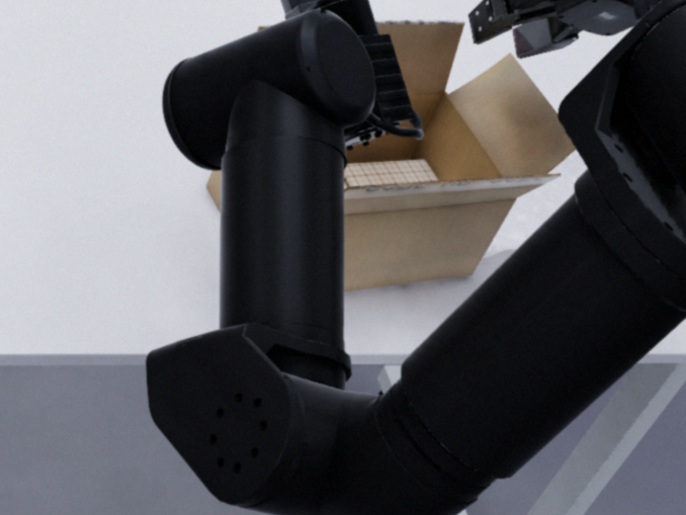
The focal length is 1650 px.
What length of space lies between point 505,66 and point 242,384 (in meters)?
0.69

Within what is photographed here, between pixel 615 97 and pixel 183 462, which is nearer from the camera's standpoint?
pixel 615 97

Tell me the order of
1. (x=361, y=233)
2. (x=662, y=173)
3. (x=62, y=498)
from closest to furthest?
(x=662, y=173), (x=361, y=233), (x=62, y=498)

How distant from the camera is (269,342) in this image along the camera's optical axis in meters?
0.94

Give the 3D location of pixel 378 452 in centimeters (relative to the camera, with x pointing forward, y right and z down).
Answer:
(87.0, 1.9, 10.3)

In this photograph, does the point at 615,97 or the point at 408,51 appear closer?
the point at 615,97

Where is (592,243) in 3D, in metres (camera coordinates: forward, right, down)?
(0.805, 0.122, -0.007)

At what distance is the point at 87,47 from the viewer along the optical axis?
155.7 cm

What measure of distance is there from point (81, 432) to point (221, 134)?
1262mm

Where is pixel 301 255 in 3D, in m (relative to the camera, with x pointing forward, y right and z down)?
(0.983, -0.025, -0.001)

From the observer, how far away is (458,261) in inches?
58.87

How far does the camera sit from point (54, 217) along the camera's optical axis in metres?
1.39

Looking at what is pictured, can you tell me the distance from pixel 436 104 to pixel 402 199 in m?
0.21

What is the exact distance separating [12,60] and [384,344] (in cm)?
42.9

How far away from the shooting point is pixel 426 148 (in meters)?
1.56

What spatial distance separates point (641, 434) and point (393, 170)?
0.58m

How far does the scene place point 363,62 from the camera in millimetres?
1054

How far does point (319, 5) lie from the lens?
3.712ft

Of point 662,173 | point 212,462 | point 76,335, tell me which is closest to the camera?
point 662,173

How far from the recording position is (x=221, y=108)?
1051 mm

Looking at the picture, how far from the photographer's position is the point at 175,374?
94.4 centimetres

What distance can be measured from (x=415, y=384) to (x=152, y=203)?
624mm

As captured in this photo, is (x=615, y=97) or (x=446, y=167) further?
(x=446, y=167)
